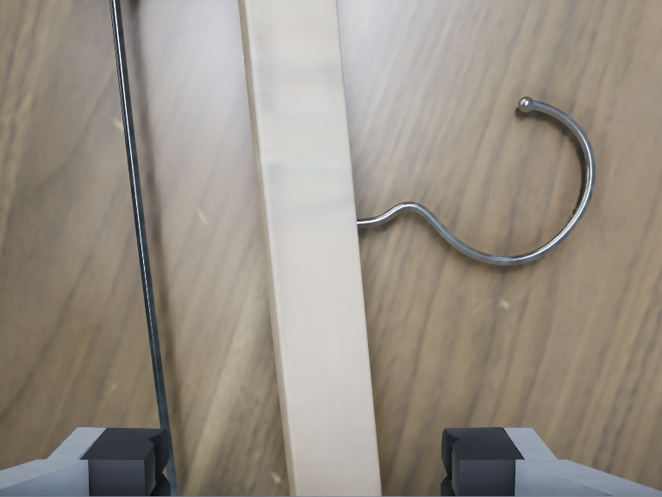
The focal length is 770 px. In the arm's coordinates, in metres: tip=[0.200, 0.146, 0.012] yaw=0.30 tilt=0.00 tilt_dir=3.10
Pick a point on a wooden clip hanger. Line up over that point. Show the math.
Wooden clip hanger: pixel (321, 403)
Going straight down, the gripper lands at: (315, 339)
Offset right in the picture: about 0.001 m
Offset up in the picture: about -0.019 m
Picture right, in the arm's axes = (cos(yaw), sin(yaw)) = (cos(0.30), sin(0.30)) = (0.955, 0.296)
Picture up, in the arm's axes = (-sin(yaw), cos(yaw)) = (-0.296, 0.955)
Move = offset right * picture right + offset up * picture up = 0.001 * (0.955, 0.296) + (-0.019) * (-0.296, 0.955) = (0.007, -0.018) m
Goal = tip + move = (0.200, 0.146) + (0.007, -0.018) = (0.207, 0.128) m
Distance to move = sqrt(0.007^2 + (-0.018)^2) = 0.019 m
Lined up to begin with (within 0.02 m)? 0.019 < 0.02, so yes
